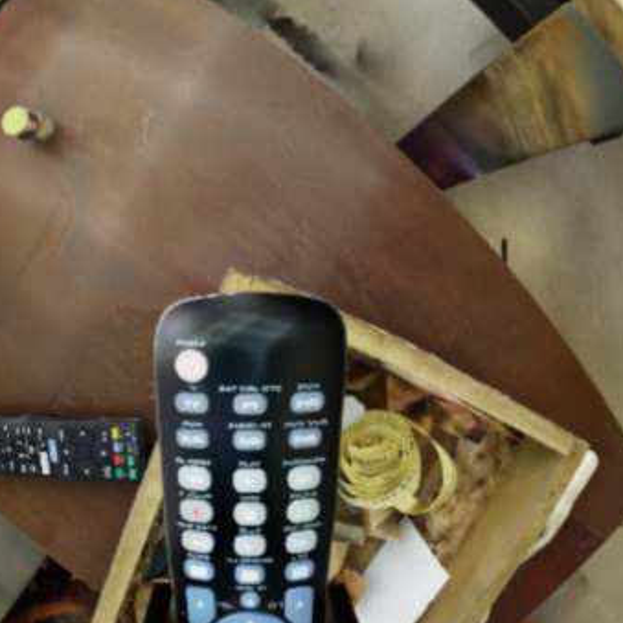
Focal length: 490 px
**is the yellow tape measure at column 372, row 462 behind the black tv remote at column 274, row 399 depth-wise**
Yes.

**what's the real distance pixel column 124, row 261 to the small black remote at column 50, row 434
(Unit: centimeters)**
12.3 cm.

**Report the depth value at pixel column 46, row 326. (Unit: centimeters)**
29.6 cm.

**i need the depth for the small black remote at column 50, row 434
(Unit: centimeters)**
28.3 cm.

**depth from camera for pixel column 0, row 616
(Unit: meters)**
0.446 m.

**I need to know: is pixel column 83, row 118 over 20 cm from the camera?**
Yes.

